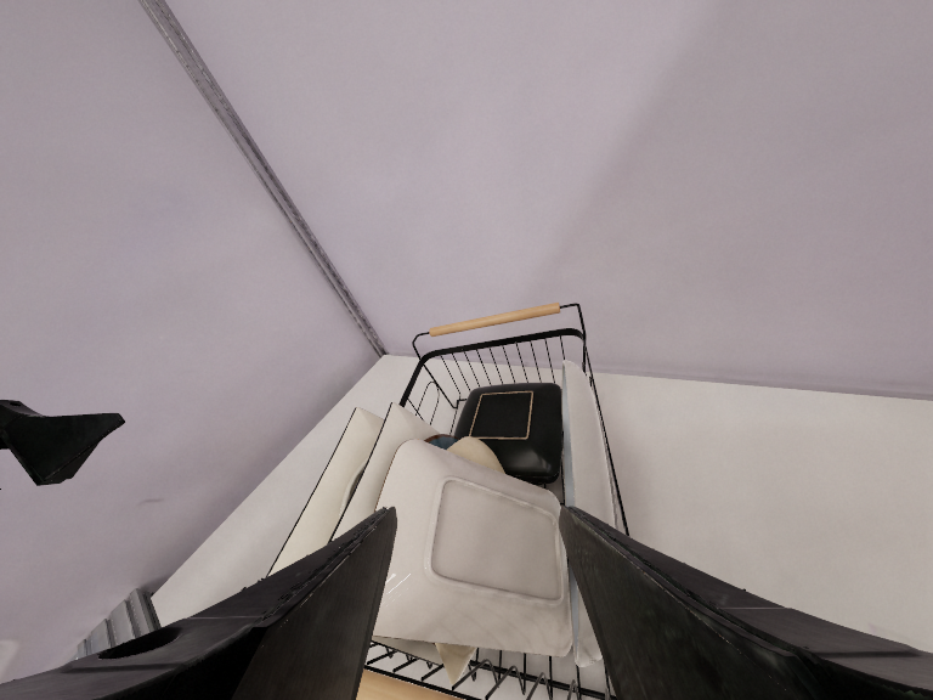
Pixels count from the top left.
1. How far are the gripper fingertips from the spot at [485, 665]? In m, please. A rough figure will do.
0.34 m
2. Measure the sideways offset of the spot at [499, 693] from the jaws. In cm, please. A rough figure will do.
3 cm to the right
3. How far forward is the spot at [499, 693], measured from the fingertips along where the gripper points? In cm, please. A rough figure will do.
3 cm
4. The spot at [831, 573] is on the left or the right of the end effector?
Right
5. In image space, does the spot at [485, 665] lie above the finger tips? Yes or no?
No
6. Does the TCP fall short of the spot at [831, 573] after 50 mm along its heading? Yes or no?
Yes
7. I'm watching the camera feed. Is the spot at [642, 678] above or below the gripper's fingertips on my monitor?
Below
